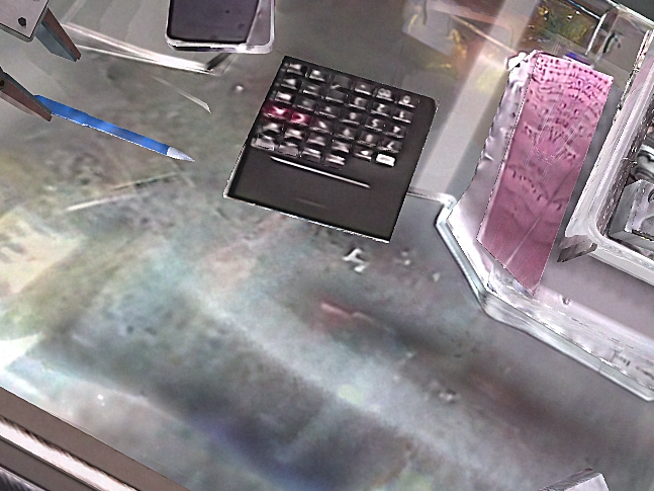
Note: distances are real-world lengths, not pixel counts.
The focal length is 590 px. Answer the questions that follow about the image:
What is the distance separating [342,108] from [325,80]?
0.027 metres

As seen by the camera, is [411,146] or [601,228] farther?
[411,146]

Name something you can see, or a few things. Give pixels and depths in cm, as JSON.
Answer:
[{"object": "black calculator", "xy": [350, 131], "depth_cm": 48.6}, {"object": "pink rectangular strip", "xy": [548, 117], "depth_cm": 48.6}, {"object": "blue pen", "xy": [60, 111], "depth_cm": 49.8}]

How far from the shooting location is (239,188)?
46.6cm

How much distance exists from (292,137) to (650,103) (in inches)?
10.65

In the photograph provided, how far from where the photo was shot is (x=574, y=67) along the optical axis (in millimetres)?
493

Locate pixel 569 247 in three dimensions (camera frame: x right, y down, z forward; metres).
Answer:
(0.189, 0.002, 0.449)

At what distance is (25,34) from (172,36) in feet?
0.658

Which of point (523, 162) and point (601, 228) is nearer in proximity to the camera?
point (601, 228)

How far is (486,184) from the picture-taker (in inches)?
18.88

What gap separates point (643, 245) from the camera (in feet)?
1.341

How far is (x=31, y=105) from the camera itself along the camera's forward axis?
1.357 ft

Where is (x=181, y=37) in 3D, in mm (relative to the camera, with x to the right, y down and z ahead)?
(-119, -170, 506)

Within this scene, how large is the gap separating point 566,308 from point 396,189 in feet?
0.546

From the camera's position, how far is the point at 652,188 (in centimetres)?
39.5

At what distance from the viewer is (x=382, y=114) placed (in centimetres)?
48.9

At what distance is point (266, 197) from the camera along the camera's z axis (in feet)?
1.523

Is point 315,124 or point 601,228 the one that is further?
point 315,124
